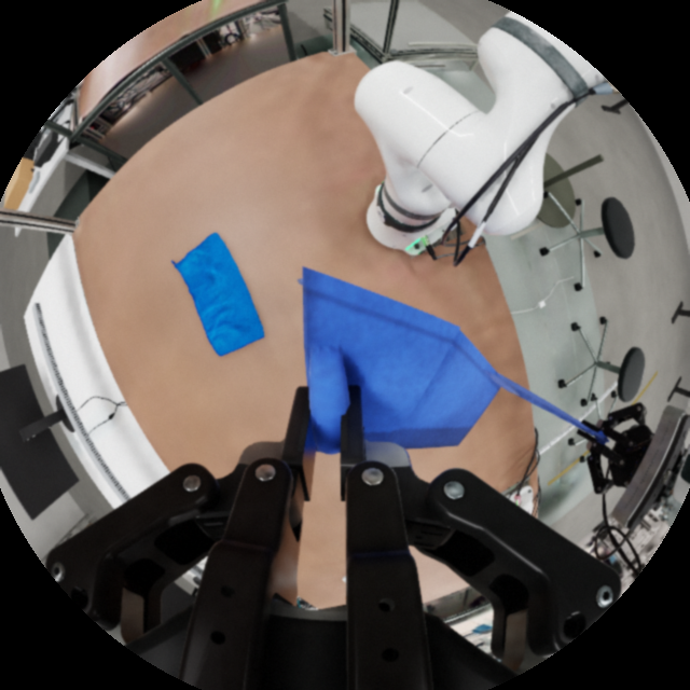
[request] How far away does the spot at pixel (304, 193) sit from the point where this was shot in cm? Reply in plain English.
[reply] I'd estimate 54.1 cm.
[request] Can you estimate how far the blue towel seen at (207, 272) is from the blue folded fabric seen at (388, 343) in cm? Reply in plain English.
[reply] They're about 62.7 cm apart.
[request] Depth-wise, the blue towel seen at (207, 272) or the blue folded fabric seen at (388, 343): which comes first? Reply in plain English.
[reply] That's the blue folded fabric.
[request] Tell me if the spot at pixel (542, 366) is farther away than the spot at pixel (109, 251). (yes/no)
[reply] yes
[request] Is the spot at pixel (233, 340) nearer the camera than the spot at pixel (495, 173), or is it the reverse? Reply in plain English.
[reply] The spot at pixel (495, 173) is in front.
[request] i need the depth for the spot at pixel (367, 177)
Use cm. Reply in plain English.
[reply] Its depth is about 53.4 cm.
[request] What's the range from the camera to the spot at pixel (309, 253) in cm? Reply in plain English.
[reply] The spot at pixel (309, 253) sits about 56.8 cm away.
